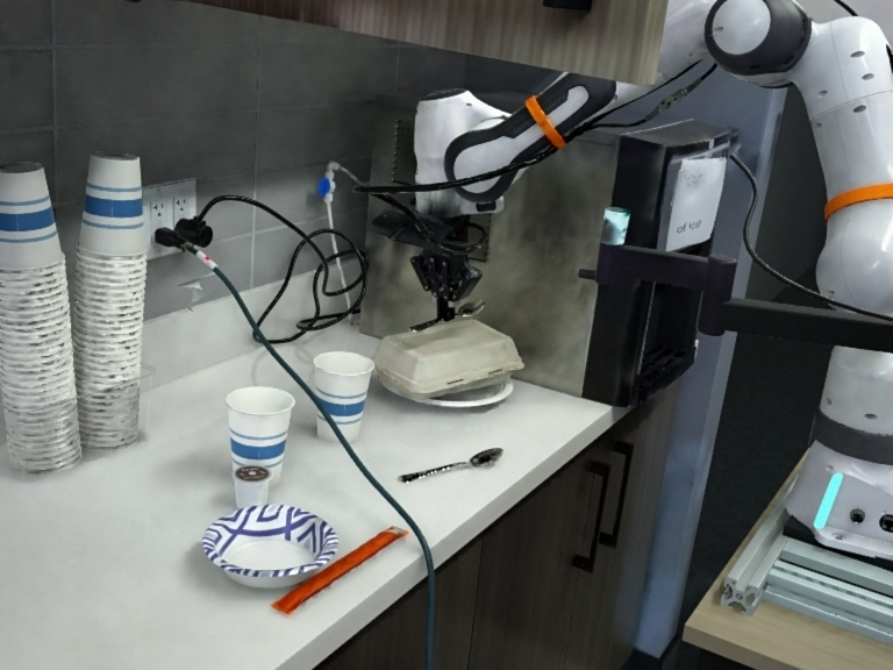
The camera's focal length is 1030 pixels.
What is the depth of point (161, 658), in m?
1.008
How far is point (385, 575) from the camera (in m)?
1.185
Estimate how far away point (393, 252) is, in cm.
187.5
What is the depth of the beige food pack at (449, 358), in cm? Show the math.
Physical span ≈ 23.0 cm
Edge pixels: (378, 373), (515, 345)
Span in the image = √((515 − 378)² + (373 − 345)²) = 140 px
Distance from the camera = focal length × physical span / span in the image = 1030 × 23.0 / 140 = 169.2 cm
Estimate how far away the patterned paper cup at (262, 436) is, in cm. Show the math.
Physical span ≈ 7.4 cm
Edge pixels: (229, 429), (285, 441)
Span in the image = √((285 − 229)² + (441 − 429)²) = 57 px
Distance from the camera = focal length × physical span / span in the image = 1030 × 7.4 / 57 = 133.7 cm
